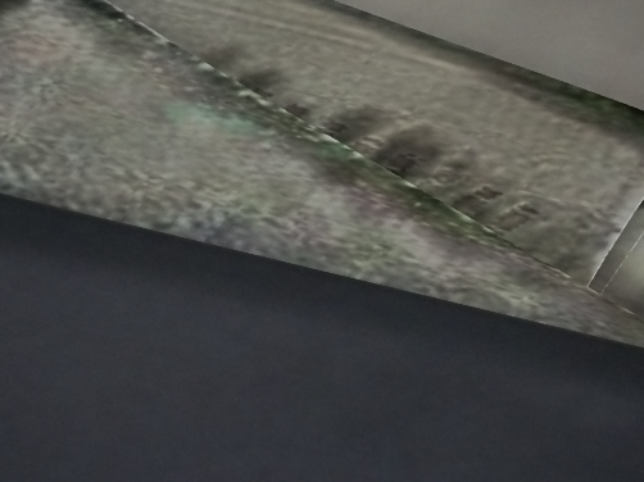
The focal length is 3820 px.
how far between the spot at pixel x=132, y=454 and the spot at pixel x=146, y=324
[A] 28 mm [B] 43 mm [C] 67 mm [D] 104 mm
=> [A]
What depth would a depth sensor at the camera report for the spot at pixel x=329, y=183?
[A] 343 mm [B] 591 mm
=> [B]
Are the camera and the spot at pixel x=146, y=324 separated by more than 1100 mm?
[A] No [B] Yes
=> [A]
If I drew a straight line from the spot at pixel x=531, y=192 to the spot at pixel x=553, y=364, how long would it be?
[A] 162 mm [B] 45 mm [C] 85 mm
=> [C]
How far does the camera sit from the spot at pixel x=556, y=324?
[A] 564 mm [B] 286 mm [C] 145 mm [D] 73 mm
=> [A]
